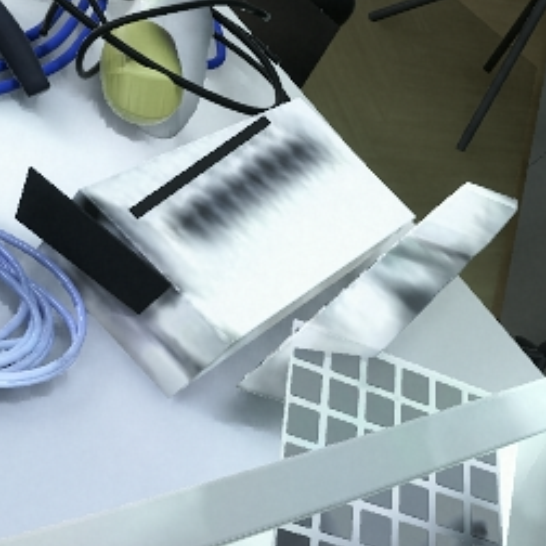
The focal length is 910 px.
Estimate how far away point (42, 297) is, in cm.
40.1
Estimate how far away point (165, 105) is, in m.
0.477
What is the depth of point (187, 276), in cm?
39.7
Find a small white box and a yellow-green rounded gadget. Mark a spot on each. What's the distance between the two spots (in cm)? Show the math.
Small white box: pixel (141, 241), depth ≈ 39.4 cm
Yellow-green rounded gadget: pixel (122, 76), depth ≈ 46.4 cm
Difference in the image plane ≈ 9.4 cm
Depth difference = 46.4 - 39.4 = 7.0 cm
Total distance = sqrt(difference in the image plane^2 + depth difference^2) = sqrt(9.4^2 + 7.0^2) = 11.7 cm
